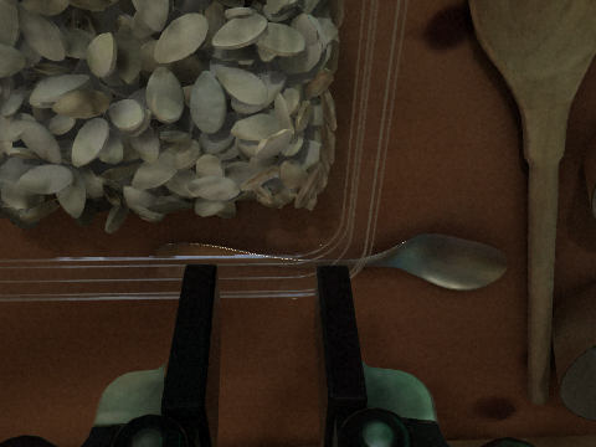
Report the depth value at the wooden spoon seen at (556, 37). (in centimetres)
The range from the camera to the wooden spoon seen at (556, 37) is 23.7 centimetres.
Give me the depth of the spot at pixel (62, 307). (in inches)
The distance from the camera to the spot at pixel (62, 307) is 12.9 inches.
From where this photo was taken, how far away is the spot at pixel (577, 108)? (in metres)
The distance between the lens and the spot at pixel (577, 108) is 0.268 metres.
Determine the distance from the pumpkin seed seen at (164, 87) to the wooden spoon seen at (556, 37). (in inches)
A straight line from the pumpkin seed seen at (164, 87) to the wooden spoon seen at (556, 37) would be 5.8 inches long.
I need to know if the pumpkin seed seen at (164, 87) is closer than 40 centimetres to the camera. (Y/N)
Y
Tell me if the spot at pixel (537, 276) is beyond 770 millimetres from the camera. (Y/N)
N
